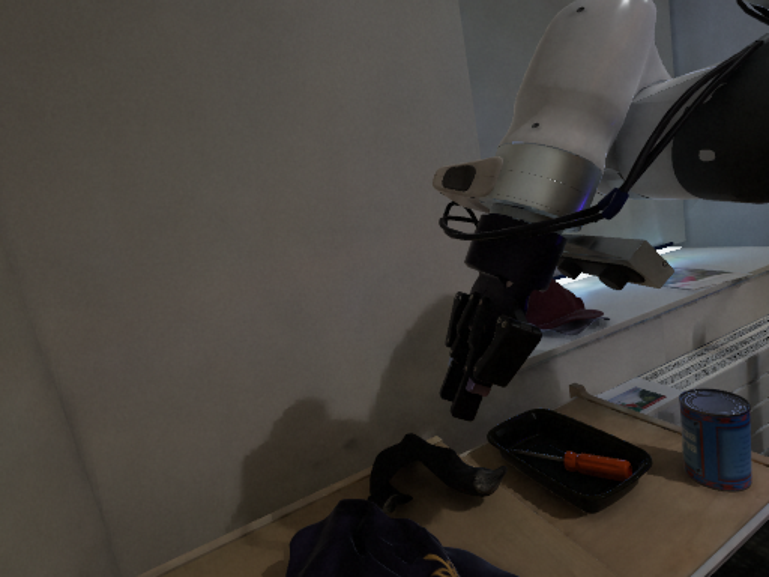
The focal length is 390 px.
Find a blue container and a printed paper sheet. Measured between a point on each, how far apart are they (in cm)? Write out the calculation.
Blue container: at (712, 430), depth ≈ 51.5 cm
Printed paper sheet: at (682, 277), depth ≈ 125.4 cm
Offset across the image ≈ 56.8 cm
Depth offset = 125.4 - 51.5 = 73.9 cm
Straight-line distance = sqrt(offset across the image^2 + depth offset^2) = sqrt(56.8^2 + 73.9^2) = 93.2 cm
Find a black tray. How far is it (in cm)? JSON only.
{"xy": [592, 490], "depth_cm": 56.5}
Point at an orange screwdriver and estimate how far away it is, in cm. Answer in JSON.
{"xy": [589, 463], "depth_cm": 58.4}
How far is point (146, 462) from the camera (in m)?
0.61
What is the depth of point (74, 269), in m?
0.56
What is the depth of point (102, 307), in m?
0.57
